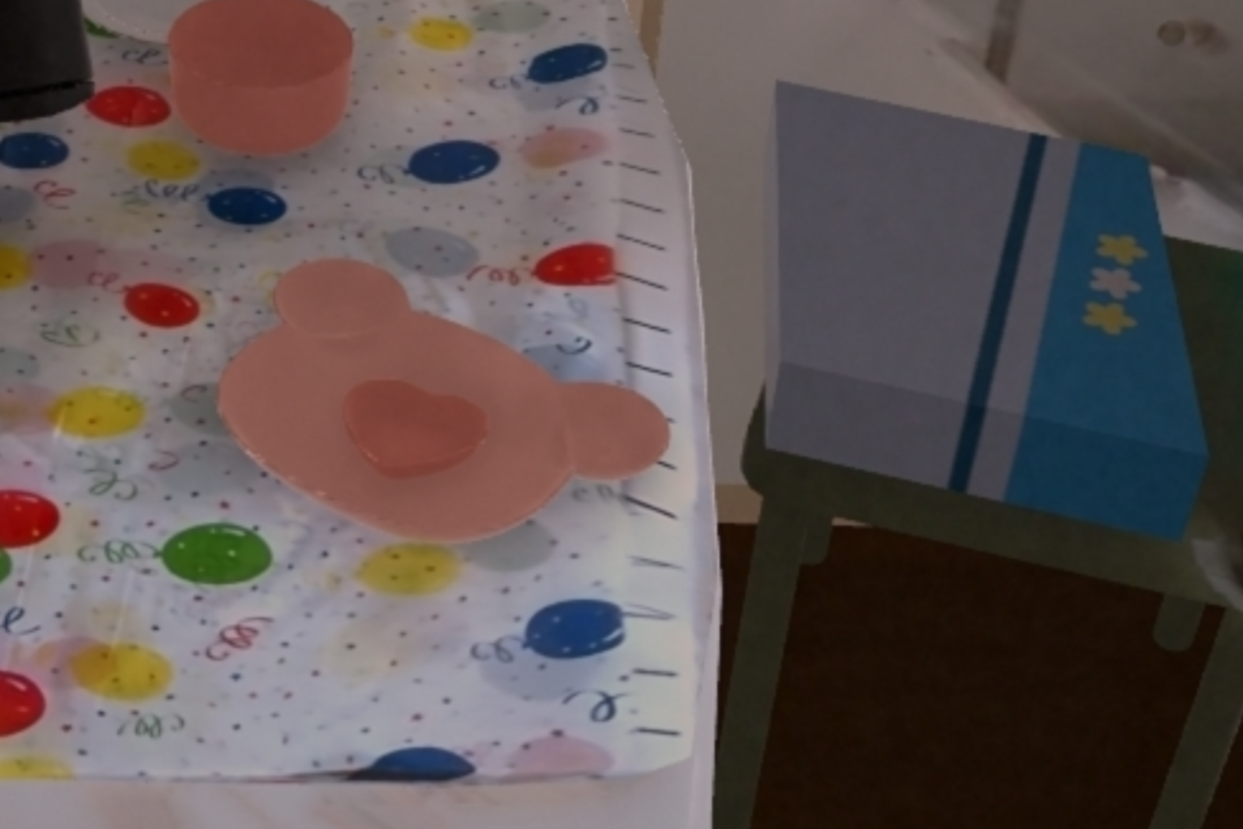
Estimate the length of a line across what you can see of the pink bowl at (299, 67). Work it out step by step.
True size ≈ 10.4 cm
Edges: (171, 73), (351, 73)
Apparent size = 351 - 171 = 180 px
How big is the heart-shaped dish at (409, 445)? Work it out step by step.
True size ≈ 7.4 cm
Edges: (342, 413), (474, 453)
Apparent size = √((474 - 342)² + (453 - 413)²) = 138 px
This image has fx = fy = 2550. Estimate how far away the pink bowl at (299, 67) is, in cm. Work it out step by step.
Depth = focal length · true size / apparent size = 2550 · 10.4 / 180 = 147.3 cm
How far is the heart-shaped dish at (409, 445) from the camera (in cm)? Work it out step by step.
Depth = focal length · true size / apparent size = 2550 · 7.4 / 138 = 136.7 cm
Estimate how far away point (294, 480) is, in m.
1.237
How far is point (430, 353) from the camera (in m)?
1.342
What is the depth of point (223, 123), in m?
1.467
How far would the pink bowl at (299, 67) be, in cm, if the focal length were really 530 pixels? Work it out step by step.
Depth = focal length · true size / apparent size = 530 · 10.4 / 180 = 30.6 cm
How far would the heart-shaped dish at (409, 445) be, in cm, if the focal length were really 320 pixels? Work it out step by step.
Depth = focal length · true size / apparent size = 320 · 7.4 / 138 = 17.2 cm
